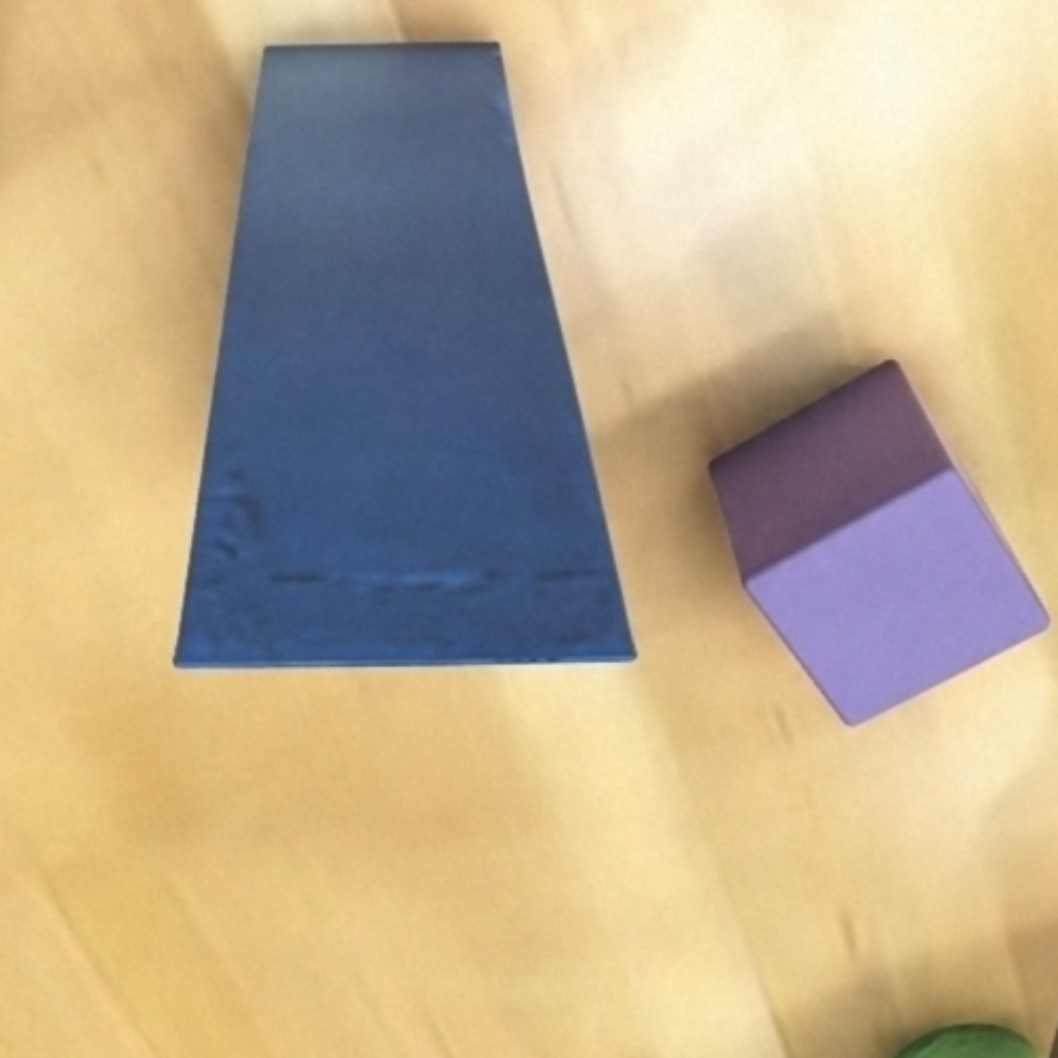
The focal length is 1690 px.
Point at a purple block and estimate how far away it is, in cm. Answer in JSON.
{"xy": [857, 512], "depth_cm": 26.2}
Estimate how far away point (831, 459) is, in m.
0.276
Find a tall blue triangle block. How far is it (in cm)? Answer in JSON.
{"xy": [373, 232], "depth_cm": 19.9}
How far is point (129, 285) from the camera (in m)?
0.279
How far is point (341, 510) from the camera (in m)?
0.148
